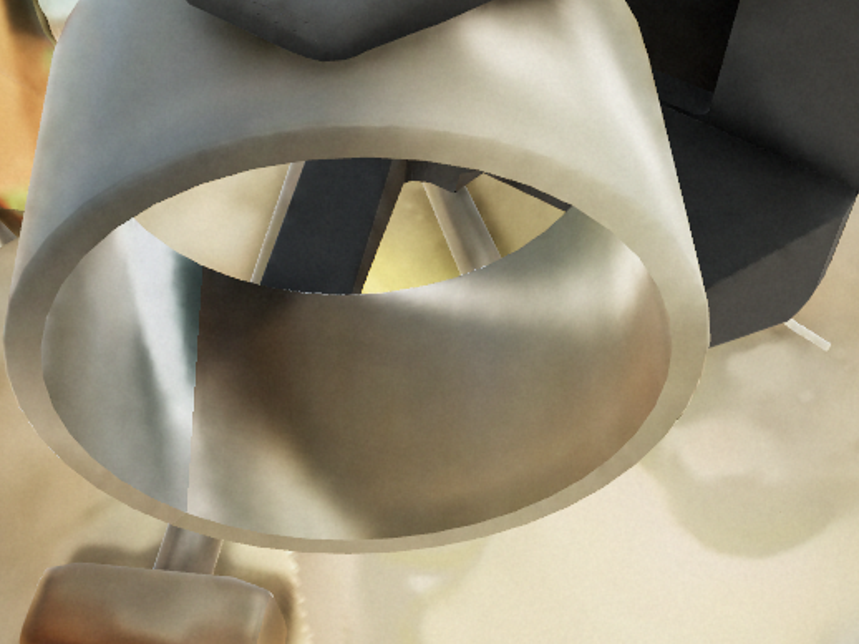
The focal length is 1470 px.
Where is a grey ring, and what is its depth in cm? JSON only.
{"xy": [130, 392], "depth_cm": 13.3}
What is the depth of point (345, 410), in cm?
14.5
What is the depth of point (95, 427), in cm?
12.6
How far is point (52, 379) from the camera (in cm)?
11.9
